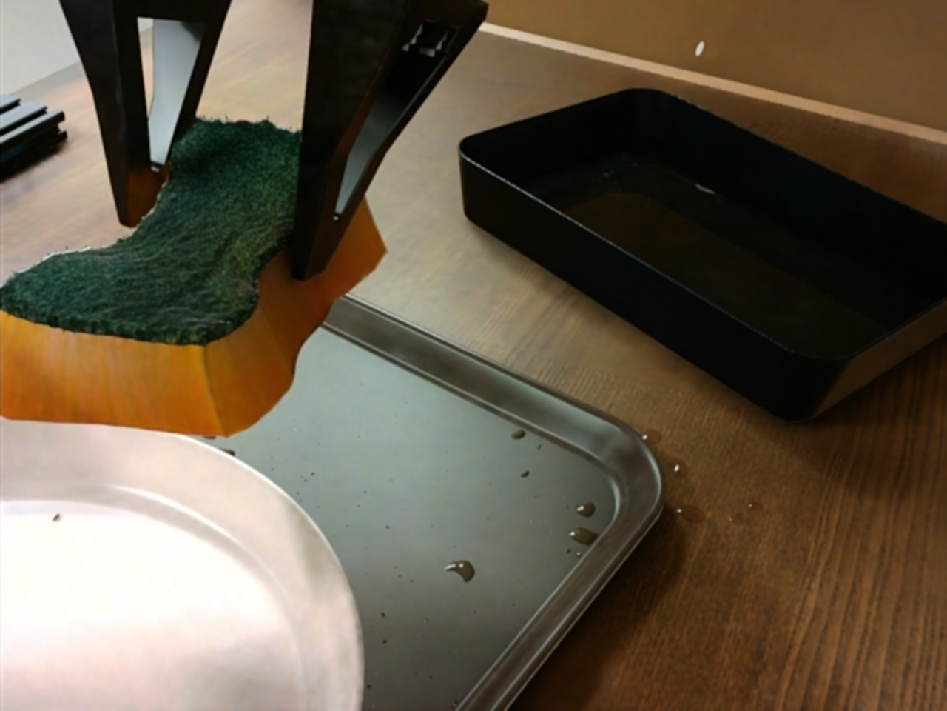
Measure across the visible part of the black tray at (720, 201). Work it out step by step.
Real span: about 28.2 cm
Edge pixels: (469, 134), (920, 348)
Span in pixels = sqrt((920 - 469)^2 + (348 - 134)^2) = 499 px
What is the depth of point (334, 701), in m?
0.265
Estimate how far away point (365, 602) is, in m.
0.410
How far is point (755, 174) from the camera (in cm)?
69.8
